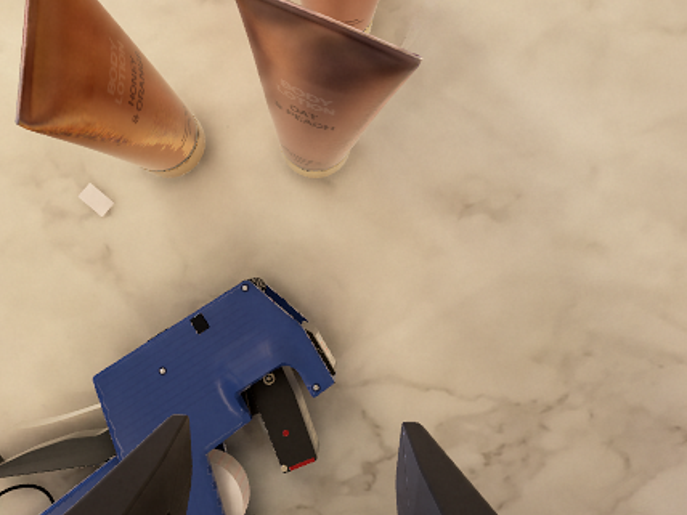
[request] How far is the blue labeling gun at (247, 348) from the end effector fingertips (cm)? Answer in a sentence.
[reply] The gap from the gripper tips to the blue labeling gun at (247, 348) is around 24.3 centimetres.
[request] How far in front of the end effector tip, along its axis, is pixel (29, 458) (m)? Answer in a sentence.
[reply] Only counting the approach direction, pixel (29, 458) is forward of the fingertip plane by 0.190 metres.
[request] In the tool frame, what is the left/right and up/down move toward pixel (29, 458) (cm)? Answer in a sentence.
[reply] In gripper coordinates, pointing the fingers straight at pixel (29, 458) calls for a shift of 16.8 centimetres left and 20.0 centimetres down.
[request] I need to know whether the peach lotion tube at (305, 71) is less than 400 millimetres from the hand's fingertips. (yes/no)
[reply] yes
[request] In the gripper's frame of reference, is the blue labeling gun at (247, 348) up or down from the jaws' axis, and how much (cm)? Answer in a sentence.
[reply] The gripper's vertical error to the blue labeling gun at (247, 348), expressed in its own frame, is 13.0 centimetres down.
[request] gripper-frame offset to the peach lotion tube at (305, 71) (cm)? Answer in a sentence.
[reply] In the gripper's own frame, the offset from the fingertips to the peach lotion tube at (305, 71) is 0.3 centimetres left, 3.3 centimetres up and 16.2 centimetres forward.
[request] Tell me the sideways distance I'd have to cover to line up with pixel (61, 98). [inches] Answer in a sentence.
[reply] The off-center distance of pixel (61, 98) from the gripper centerline is 3.7 inches left.
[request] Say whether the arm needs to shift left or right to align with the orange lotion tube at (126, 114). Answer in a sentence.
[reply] To grasp the orange lotion tube at (126, 114), the jaws have to slide left.
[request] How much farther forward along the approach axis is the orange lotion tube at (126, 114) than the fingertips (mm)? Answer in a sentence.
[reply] The orange lotion tube at (126, 114) lies ahead of the gripper tips, along the gripper axis, by 188 millimetres.
